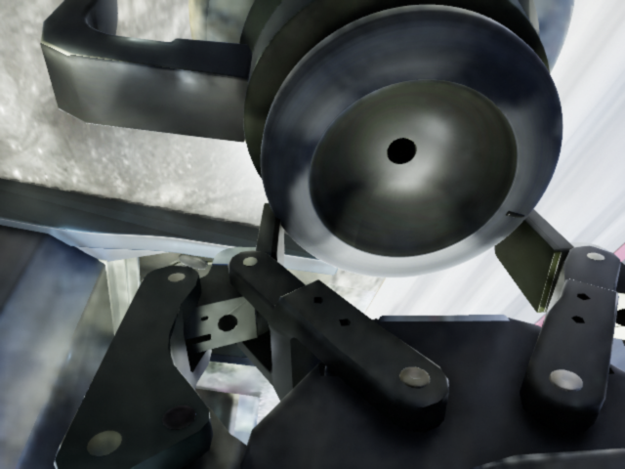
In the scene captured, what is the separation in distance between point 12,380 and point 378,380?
32.0cm

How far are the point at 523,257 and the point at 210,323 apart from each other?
3.94 inches

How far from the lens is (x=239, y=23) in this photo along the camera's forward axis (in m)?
0.167

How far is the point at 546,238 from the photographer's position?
0.442 feet

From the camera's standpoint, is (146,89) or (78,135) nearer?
(146,89)

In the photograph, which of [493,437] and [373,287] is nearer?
[493,437]

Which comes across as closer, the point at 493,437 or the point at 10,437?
the point at 493,437

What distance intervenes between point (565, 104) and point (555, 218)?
0.470m

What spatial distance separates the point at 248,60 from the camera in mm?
149

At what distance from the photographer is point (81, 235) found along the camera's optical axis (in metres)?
0.373

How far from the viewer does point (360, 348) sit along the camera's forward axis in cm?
8.5

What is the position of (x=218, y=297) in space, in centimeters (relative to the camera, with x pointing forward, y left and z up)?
(11.6, 2.4, -1.6)

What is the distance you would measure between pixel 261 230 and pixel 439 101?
65mm

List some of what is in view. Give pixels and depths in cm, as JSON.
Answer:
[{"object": "small lid", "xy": [398, 193], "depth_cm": 15.6}]

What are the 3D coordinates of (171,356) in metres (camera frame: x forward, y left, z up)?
(0.091, 0.028, -0.024)

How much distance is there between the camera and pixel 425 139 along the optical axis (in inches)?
5.70

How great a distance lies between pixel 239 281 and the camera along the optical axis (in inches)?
4.47

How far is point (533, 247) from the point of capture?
0.460 feet
